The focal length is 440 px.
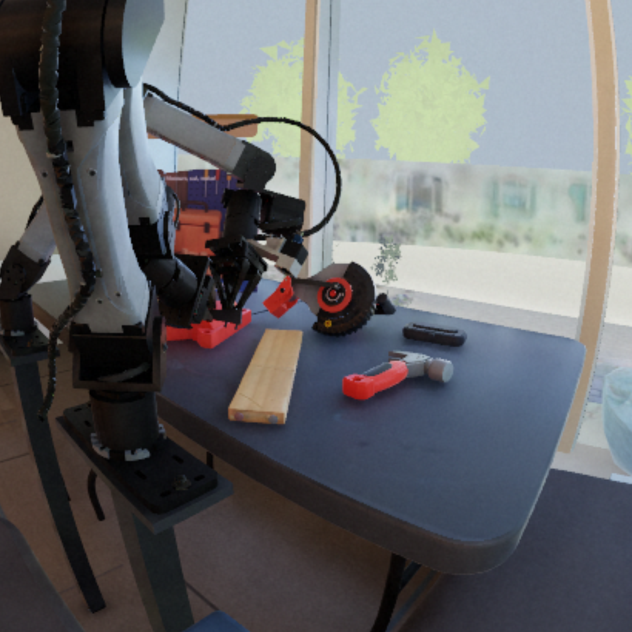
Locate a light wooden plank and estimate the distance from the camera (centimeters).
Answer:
(272, 381), 55.0 centimeters

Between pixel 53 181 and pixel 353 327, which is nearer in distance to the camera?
pixel 53 181

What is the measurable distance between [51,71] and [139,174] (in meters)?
0.18

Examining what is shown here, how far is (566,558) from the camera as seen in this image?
0.54m

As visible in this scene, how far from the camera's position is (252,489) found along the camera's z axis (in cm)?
140.4

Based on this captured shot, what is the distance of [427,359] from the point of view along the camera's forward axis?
1.987 ft

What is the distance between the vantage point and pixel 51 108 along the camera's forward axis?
0.580 ft

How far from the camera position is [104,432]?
35.9 cm

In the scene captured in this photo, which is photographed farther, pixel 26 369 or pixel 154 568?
pixel 26 369

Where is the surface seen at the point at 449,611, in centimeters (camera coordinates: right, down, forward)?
(17.5, 40.7, 49.4)

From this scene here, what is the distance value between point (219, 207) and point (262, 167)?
37.4cm

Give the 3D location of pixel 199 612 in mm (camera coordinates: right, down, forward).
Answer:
(-276, 734, 894)

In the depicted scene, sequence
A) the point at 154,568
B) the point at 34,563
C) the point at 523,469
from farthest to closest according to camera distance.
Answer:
1. the point at 34,563
2. the point at 154,568
3. the point at 523,469

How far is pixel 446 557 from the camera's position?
308 millimetres

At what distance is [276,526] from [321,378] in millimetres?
848

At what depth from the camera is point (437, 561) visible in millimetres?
314

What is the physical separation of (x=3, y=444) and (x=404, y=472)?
1685 millimetres

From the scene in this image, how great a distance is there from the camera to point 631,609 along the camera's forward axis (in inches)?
16.27
